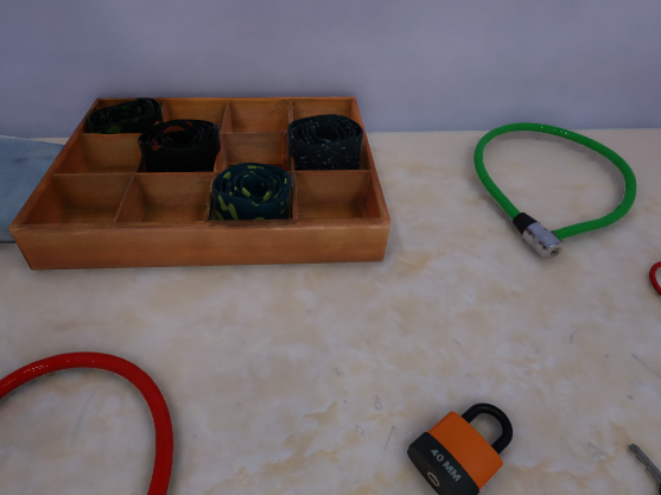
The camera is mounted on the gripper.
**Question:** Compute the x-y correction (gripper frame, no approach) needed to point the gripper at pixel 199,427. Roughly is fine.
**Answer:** Left by 0.09m / down by 0.18m.

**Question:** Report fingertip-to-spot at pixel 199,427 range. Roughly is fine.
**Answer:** 0.26m.

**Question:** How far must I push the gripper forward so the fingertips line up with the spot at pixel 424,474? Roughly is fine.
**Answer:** 0.14m.

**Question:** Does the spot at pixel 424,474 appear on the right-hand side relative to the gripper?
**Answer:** Yes.

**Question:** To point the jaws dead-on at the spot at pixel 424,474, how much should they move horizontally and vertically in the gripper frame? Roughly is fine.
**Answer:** Right by 0.07m / down by 0.19m.

